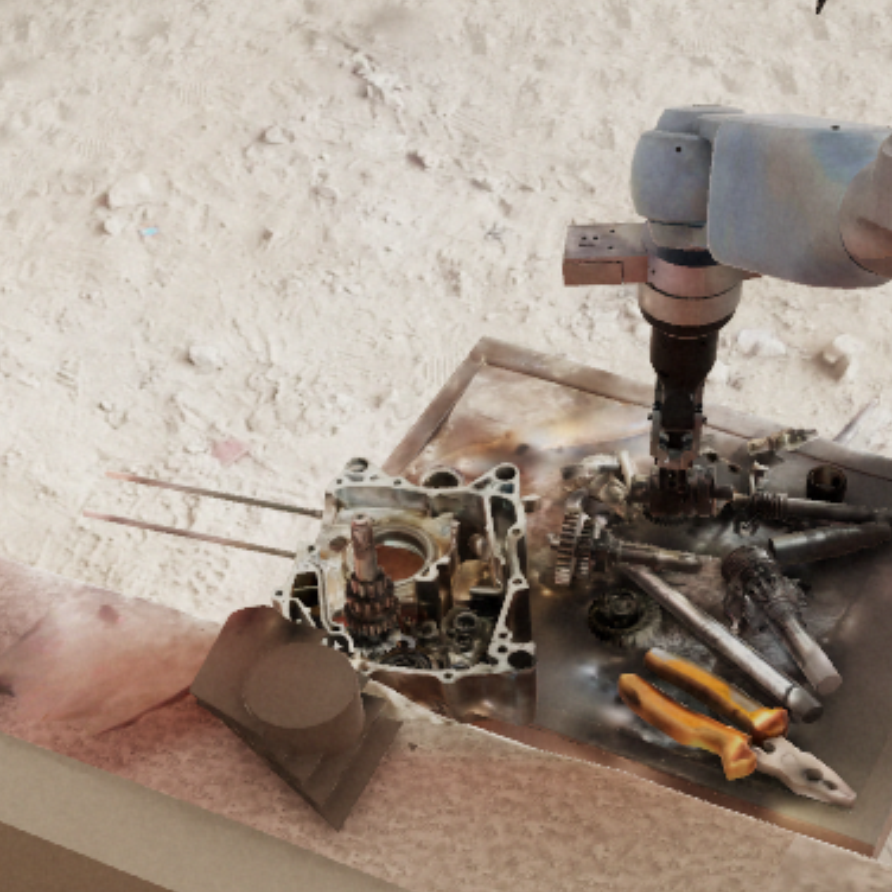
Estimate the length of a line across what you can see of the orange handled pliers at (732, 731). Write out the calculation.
Real size ≈ 19.7 cm
Endpoints: (623, 673), (855, 797)
Apparent size = √((855 − 623)² + (797 − 673)²) = 263 px
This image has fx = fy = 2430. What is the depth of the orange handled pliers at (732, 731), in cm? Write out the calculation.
Distance from the camera = focal length × real size / apparent size = 2430 × 19.7 / 263 = 182.0 cm
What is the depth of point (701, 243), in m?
1.639
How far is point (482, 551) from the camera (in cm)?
196.1
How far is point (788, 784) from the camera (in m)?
1.763
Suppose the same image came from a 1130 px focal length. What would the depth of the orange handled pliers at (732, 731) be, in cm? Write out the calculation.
Distance from the camera = focal length × real size / apparent size = 1130 × 19.7 / 263 = 84.6 cm
